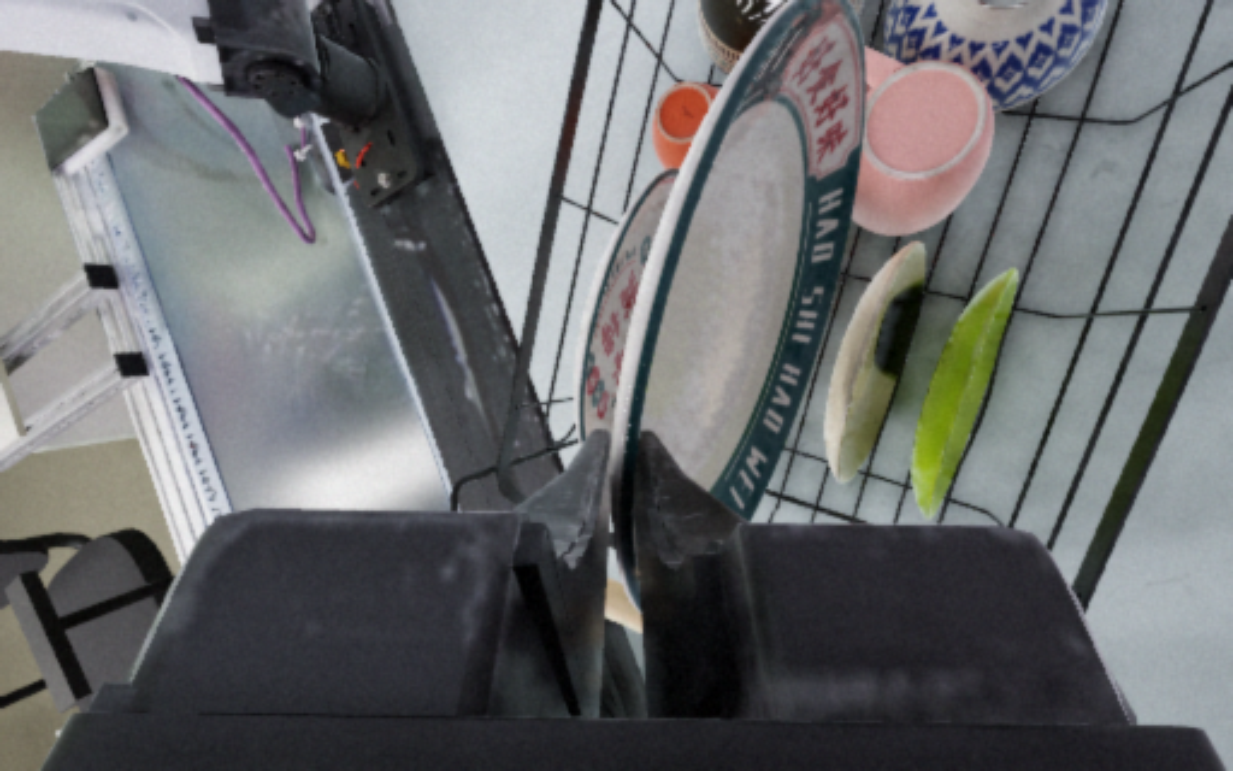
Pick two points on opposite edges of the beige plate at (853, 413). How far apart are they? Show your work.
Actual size ≈ 13.2 cm
Edges: (832, 472), (908, 243)
Size in the image = sqrt((908 - 832)^2 + (472 - 243)^2) = 241 px
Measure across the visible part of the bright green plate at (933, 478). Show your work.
Actual size ≈ 12.7 cm
Edges: (917, 505), (993, 279)
Size in the image = sqrt((993 - 917)^2 + (505 - 279)^2) = 238 px
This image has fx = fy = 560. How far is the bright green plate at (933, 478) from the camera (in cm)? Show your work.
Depth = focal length * actual size / size in the image = 560 * 12.7 / 238 = 29.9 cm
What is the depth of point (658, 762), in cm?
2.7
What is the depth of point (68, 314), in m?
0.76
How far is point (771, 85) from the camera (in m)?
0.16
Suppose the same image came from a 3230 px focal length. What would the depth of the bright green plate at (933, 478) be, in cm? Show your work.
Depth = focal length * actual size / size in the image = 3230 * 12.7 / 238 = 172.4 cm
